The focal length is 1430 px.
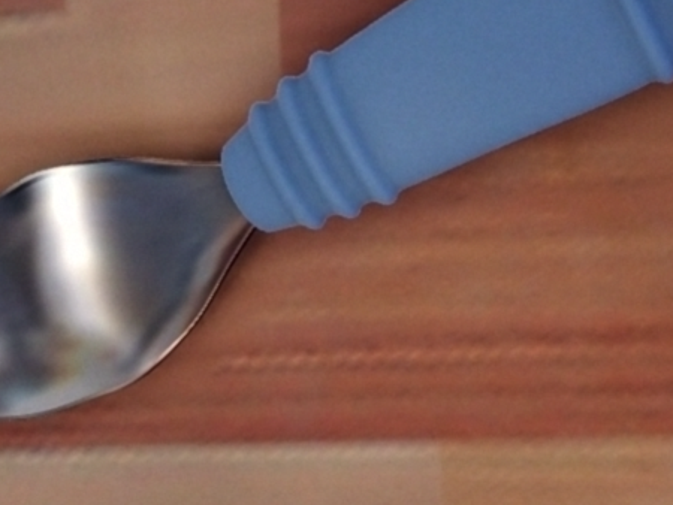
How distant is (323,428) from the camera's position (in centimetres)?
18.4

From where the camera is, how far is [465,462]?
0.18m

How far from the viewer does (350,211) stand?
0.17m

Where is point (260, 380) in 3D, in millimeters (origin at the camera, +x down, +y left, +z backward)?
(17, 10, -188)

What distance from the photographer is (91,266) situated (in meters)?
0.20

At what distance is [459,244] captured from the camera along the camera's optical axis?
0.18m

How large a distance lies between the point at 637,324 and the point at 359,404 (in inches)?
1.47

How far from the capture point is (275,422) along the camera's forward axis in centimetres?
18.7

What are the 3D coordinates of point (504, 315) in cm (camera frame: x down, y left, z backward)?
(0.8, -2.1, -17.6)

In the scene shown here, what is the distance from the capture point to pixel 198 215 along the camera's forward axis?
187 millimetres

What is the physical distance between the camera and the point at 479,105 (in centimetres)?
16.1

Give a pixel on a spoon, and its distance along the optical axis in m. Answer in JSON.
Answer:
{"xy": [94, 230], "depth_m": 0.195}

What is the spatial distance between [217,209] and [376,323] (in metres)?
0.03

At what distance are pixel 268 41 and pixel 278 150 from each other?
0.02 meters

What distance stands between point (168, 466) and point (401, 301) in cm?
3.9
